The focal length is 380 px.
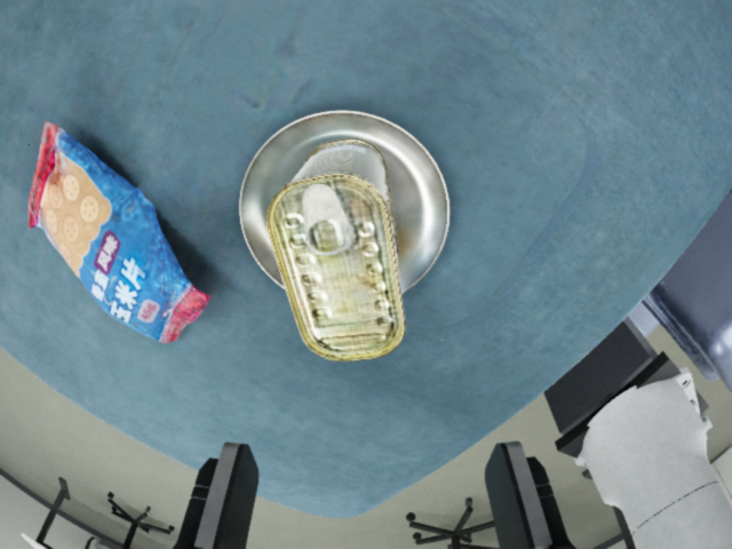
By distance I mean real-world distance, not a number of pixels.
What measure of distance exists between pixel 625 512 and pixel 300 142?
463 millimetres

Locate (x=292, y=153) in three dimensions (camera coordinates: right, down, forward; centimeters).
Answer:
(-4.7, -7.7, 23.0)

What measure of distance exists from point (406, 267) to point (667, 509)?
1.118ft

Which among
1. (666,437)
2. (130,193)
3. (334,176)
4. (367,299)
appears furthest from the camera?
(666,437)

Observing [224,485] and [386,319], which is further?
[386,319]

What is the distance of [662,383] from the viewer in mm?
316

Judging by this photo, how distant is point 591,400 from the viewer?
363 millimetres

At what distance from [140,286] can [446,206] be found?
22.2 centimetres

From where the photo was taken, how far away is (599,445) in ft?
1.102

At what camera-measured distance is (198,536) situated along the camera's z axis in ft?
0.237

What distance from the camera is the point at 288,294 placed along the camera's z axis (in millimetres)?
175

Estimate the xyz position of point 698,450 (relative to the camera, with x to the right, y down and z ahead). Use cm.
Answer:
(33.9, 17.9, 24.6)

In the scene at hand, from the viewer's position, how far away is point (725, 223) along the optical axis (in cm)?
32.6

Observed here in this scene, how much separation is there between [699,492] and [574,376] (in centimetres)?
21.8

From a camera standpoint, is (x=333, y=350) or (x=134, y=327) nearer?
(x=333, y=350)

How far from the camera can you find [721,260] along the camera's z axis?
0.319m

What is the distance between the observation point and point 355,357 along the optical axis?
0.639 ft
